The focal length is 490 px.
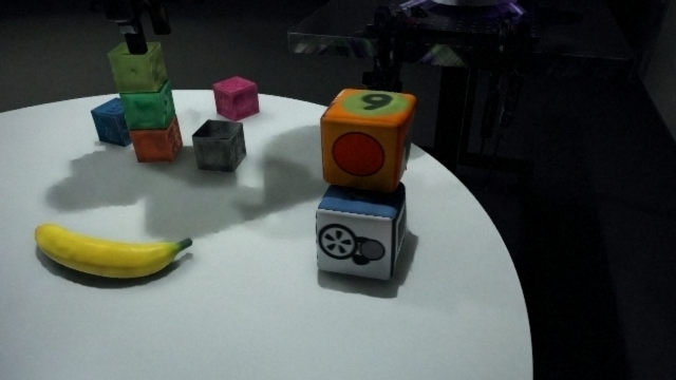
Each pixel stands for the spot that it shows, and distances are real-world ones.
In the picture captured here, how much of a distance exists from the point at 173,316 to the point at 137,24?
1.115ft

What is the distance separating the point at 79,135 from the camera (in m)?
0.797

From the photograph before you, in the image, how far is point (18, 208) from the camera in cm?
62.4

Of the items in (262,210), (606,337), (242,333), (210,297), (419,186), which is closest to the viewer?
(242,333)

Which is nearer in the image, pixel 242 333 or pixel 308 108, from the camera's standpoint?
pixel 242 333

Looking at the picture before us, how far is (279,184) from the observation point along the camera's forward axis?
2.171 ft

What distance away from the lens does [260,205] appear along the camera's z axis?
620 millimetres

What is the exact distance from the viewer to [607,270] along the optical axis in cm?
156.1

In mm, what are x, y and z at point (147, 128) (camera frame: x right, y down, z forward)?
(-267, -86, 688)

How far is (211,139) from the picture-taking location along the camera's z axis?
26.22 inches

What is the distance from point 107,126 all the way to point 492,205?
1475mm

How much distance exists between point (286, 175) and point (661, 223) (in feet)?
5.397

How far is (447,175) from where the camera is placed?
0.672 m

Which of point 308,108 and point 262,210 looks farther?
point 308,108

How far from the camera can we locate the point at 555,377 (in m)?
1.241

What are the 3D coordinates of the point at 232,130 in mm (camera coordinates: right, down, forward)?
(-146, -83, 684)

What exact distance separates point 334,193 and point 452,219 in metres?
0.174
